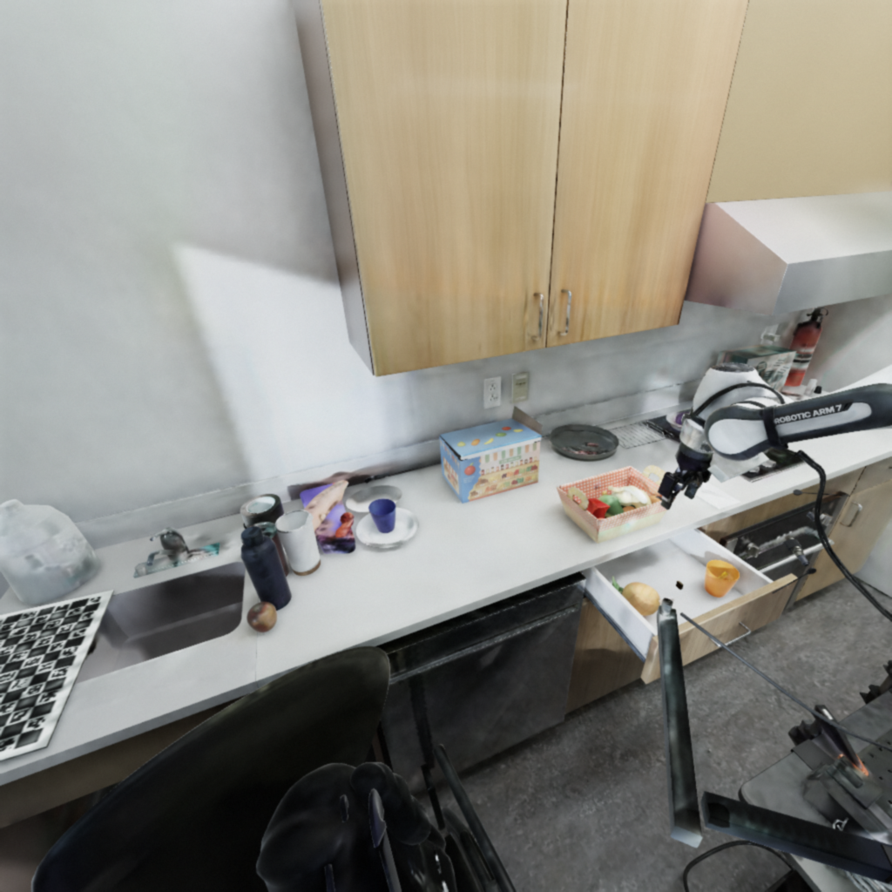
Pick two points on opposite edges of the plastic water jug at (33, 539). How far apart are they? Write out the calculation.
Physical size ≈ 27.3 cm
Endpoints: (7, 500), (69, 593)
Apparent size = √((69 − 7)² + (593 − 500)²) = 112 px
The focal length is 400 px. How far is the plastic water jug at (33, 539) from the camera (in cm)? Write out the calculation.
Depth = focal length × physical size / apparent size = 400 × 27.3 / 112 = 97.5 cm
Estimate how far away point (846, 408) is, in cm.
58.2
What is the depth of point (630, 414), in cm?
178.3
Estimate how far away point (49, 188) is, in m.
0.86
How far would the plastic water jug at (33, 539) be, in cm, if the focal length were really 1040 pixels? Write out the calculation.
Depth = focal length × physical size / apparent size = 1040 × 27.3 / 112 = 253.5 cm
